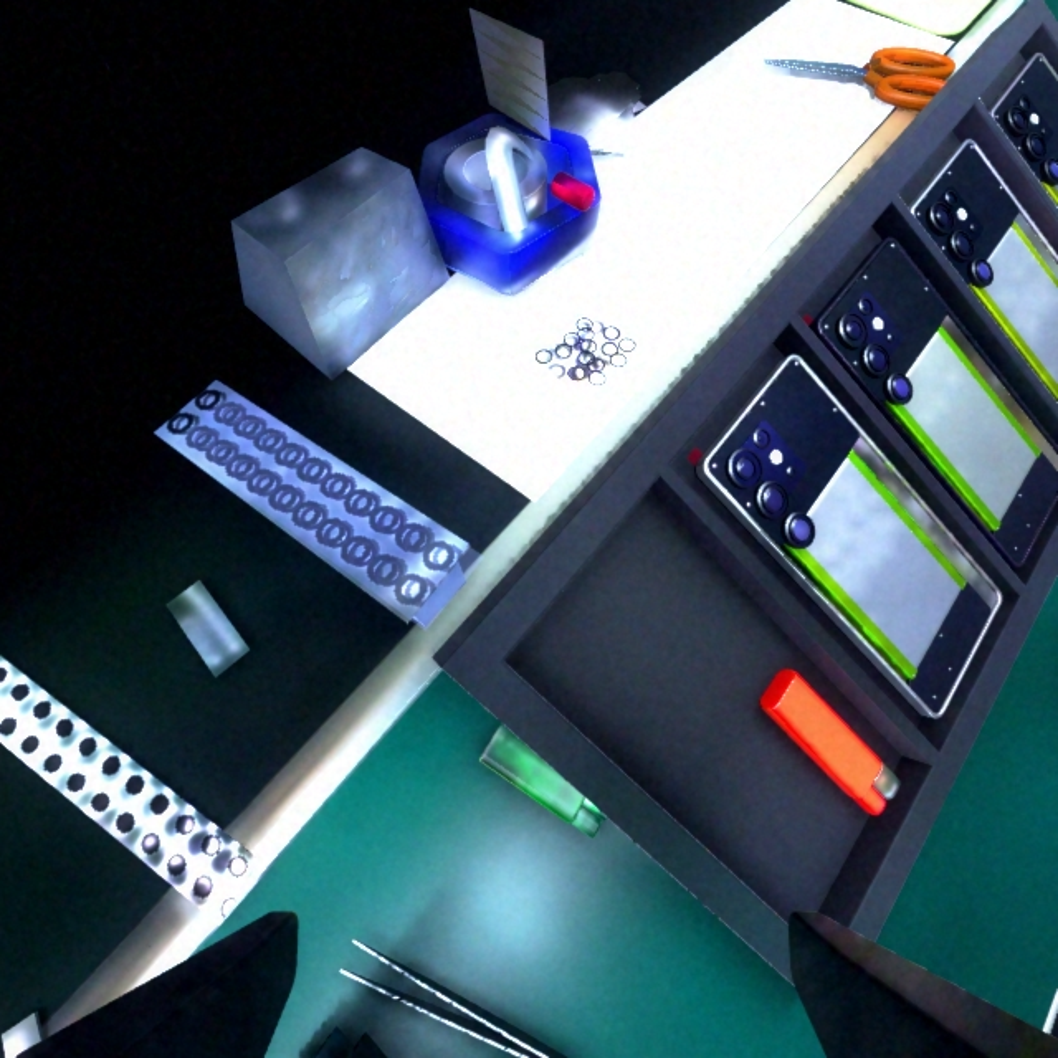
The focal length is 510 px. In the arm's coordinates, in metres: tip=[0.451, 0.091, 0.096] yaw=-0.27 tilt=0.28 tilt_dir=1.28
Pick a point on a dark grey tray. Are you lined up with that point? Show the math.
Dark grey tray: at (667, 676)
Spot straight below the gripper: (530, 804)
Gap right in the image ≈ 0.054 m
Gap up in the image ≈ 0.053 m
Image right, in the arm's axes = (cos(yaw), sin(yaw)) = (cos(-0.27), sin(-0.27)) = (0.964, -0.267)
Image up, in the arm's axes = (-sin(yaw), cos(yaw)) = (0.267, 0.964)
Move = gap right * image right + gap up * image up = 0.054 * (0.964, -0.267) + 0.053 * (0.267, 0.964) = (0.066, 0.037) m
Goal = tip + move = (0.451, 0.091) + (0.066, 0.037) = (0.517, 0.128) m
Length of the move = sqrt(0.066^2 + 0.037^2) = 0.076 m
Lined up (within 0.02 m)? 0.076 >= 0.02, so no
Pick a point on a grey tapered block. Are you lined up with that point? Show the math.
Grey tapered block: at (298, 260)
Spot straight below the gripper: (530, 804)
Gap right in the image ≈ -0.117 m
Gap up in the image ≈ 0.249 m
Image right, in the arm's axes = (cos(yaw), sin(yaw)) = (cos(-0.27), sin(-0.27)) = (0.964, -0.267)
Image up, in the arm's axes = (-sin(yaw), cos(yaw)) = (0.267, 0.964)
Move = gap right * image right + gap up * image up = -0.117 * (0.964, -0.267) + 0.249 * (0.267, 0.964) = (-0.046, 0.271) m
Goal = tip + move = (0.451, 0.091) + (-0.046, 0.271) = (0.405, 0.362) m
Length of the move = sqrt((-0.046)^2 + 0.271^2) = 0.275 m
Lined up (within 0.02 m)? 0.275 >= 0.02, so no
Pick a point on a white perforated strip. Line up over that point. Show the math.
White perforated strip: at (142, 820)
Spot straight below the gripper: (530, 804)
Gap right in the image ≈ -0.178 m
Gap up in the image ≈ -0.007 m
Image right, in the arm's axes = (cos(yaw), sin(yaw)) = (cos(-0.27), sin(-0.27)) = (0.964, -0.267)
Image up, in the arm's axes = (-sin(yaw), cos(yaw)) = (0.267, 0.964)
Move = gap right * image right + gap up * image up = -0.178 * (0.964, -0.267) + (-0.007) * (0.267, 0.964) = (-0.173, 0.041) m
Goal = tip + move = (0.451, 0.091) + (-0.173, 0.041) = (0.278, 0.132) m
Length of the move = sqrt((-0.173)^2 + 0.041^2) = 0.178 m
Lined up before the move (within 0.02 m)? 0.178 >= 0.02, so no
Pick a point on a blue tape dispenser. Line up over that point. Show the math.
Blue tape dispenser: at (529, 209)
Spot straight below the gripper: (530, 804)
Gap right in the image ≈ -0.002 m
Gap up in the image ≈ 0.367 m
Image right, in the arm's axes = (cos(yaw), sin(yaw)) = (cos(-0.27), sin(-0.27)) = (0.964, -0.267)
Image up, in the arm's axes = (-sin(yaw), cos(yaw)) = (0.267, 0.964)
Move = gap right * image right + gap up * image up = -0.002 * (0.964, -0.267) + 0.367 * (0.267, 0.964) = (0.096, 0.354) m
Goal = tip + move = (0.451, 0.091) + (0.096, 0.354) = (0.547, 0.445) m
Length of the move = sqrt(0.096^2 + 0.354^2) = 0.367 m
Lined up before the move (within 0.02 m)? 0.367 >= 0.02, so no
